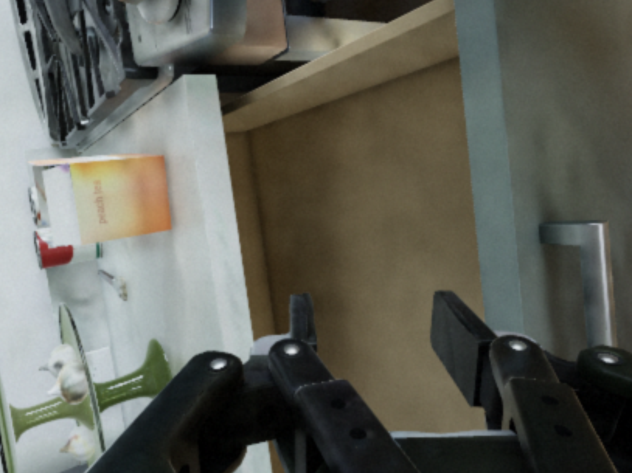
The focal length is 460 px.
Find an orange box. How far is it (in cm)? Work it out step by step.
Position in the image: (142, 202)
Endpoints: (96, 156), (105, 241)
Span in the image = √((105 - 96)² + (241 - 156)²) = 85 px
Physical span ≈ 9.3 cm
Distance = focal length × physical span / span in the image = 460 × 9.3 / 85 = 50.3 cm
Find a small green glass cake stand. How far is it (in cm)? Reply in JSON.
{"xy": [3, 436], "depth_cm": 53.4}
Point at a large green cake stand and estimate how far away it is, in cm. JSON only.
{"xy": [154, 368], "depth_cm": 66.9}
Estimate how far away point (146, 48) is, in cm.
44.6
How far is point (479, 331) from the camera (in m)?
0.13
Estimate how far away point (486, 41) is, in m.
0.23
